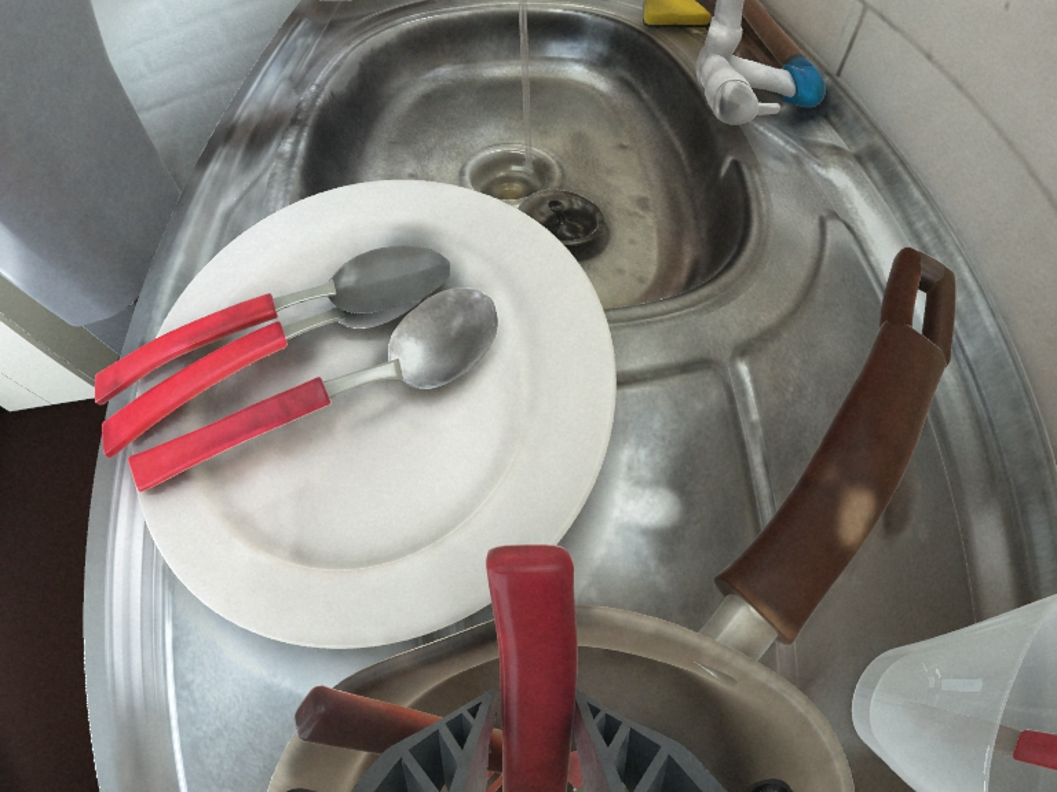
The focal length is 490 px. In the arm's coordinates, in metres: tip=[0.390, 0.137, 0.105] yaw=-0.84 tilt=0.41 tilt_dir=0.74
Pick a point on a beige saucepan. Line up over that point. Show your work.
Beige saucepan: at (716, 703)
Going straight down, the gripper lands at: (532, 658)
Error right in the image ≈ 0.074 m
Error up in the image ≈ -0.025 m
Image right, in the arm's axes = (cos(yaw), sin(yaw)) = (cos(-0.84), sin(-0.84)) = (0.667, -0.745)
Image up, in the arm's axes = (-sin(yaw), cos(yaw)) = (0.745, 0.667)
Move = error right × image right + error up × image up = 0.074 × (0.667, -0.745) + (-0.025) × (0.745, 0.667) = (0.031, -0.072) m
Target = tip + move = (0.390, 0.137) + (0.031, -0.072) = (0.421, 0.065) m
Distance to move = √(0.031² + (-0.072)²) = 0.078 m
Lined up before the move (within 0.02 m)? 0.078 ≥ 0.02, so no
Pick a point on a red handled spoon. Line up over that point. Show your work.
Red handled spoon: at (353, 282)
Going straight down, the gripper lands at: (532, 658)
Error right in the image ≈ -0.089 m
Error up in the image ≈ 0.171 m
Image right, in the arm's axes = (cos(yaw), sin(yaw)) = (cos(-0.84), sin(-0.84)) = (0.667, -0.745)
Image up, in the arm's axes = (-sin(yaw), cos(yaw)) = (0.745, 0.667)
Move = error right × image right + error up × image up = -0.089 × (0.667, -0.745) + 0.171 × (0.745, 0.667) = (0.068, 0.180) m
Target = tip + move = (0.390, 0.137) + (0.068, 0.180) = (0.458, 0.317) m
Distance to move = √(0.068² + 0.180²) = 0.192 m
Lined up before the move (within 0.02 m)? 0.192 ≥ 0.02, so no
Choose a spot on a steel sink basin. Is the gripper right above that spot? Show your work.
Steel sink basin: at (716, 205)
Going straight down, the gripper lands at: (532, 658)
Error right in the image ≈ 0.145 m
Error up in the image ≈ 0.295 m
Image right, in the arm's axes = (cos(yaw), sin(yaw)) = (cos(-0.84), sin(-0.84)) = (0.667, -0.745)
Image up, in the arm's axes = (-sin(yaw), cos(yaw)) = (0.745, 0.667)
Move = error right × image right + error up × image up = 0.145 × (0.667, -0.745) + 0.295 × (0.745, 0.667) = (0.316, 0.089) m
Target = tip + move = (0.390, 0.137) + (0.316, 0.089) = (0.706, 0.226) m
Distance to move = √(0.316² + 0.089²) = 0.328 m
Lined up (within 0.02 m)? 0.328 ≥ 0.02, so no
